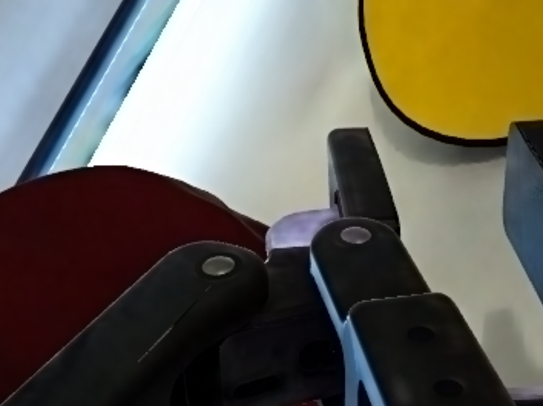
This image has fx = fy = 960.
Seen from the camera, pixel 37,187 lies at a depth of 30.8 centimetres.
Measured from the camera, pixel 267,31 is 54.4 centimetres away.
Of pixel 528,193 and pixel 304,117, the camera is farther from pixel 304,117.
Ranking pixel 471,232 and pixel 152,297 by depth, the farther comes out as pixel 471,232.
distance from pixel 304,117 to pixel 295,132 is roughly 0.9 centimetres
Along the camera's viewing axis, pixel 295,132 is 44.9 centimetres out.
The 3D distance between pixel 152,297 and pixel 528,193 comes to 7.2 centimetres.
